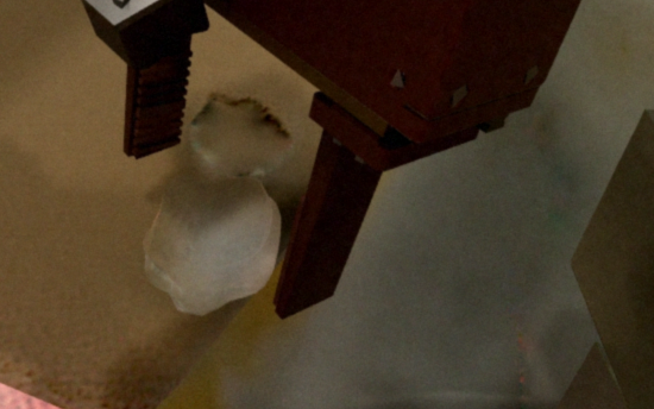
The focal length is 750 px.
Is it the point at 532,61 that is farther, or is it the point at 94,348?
the point at 94,348

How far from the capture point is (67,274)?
0.900 ft

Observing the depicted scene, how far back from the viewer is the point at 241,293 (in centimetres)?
25.8

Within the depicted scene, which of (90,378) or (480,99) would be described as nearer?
(480,99)

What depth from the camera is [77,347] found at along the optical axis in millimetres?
256

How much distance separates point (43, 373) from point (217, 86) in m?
0.172

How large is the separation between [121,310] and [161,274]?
0.027 meters

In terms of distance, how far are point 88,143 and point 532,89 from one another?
0.209 m

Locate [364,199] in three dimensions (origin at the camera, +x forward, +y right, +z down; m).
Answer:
(0.217, 0.011, -0.002)

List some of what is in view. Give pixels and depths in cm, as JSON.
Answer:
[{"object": "small whitish wad", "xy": [227, 243], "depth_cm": 25.5}]

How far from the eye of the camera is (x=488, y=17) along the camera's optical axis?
0.481 ft

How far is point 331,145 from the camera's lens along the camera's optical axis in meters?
0.194

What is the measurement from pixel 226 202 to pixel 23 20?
0.190 metres

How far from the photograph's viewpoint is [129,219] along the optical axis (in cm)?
29.7

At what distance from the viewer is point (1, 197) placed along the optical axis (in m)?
0.292

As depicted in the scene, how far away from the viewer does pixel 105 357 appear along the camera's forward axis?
0.256 m

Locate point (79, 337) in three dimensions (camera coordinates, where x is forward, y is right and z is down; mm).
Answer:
(259, -86, 46)

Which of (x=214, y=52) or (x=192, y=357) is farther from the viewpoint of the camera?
(x=214, y=52)
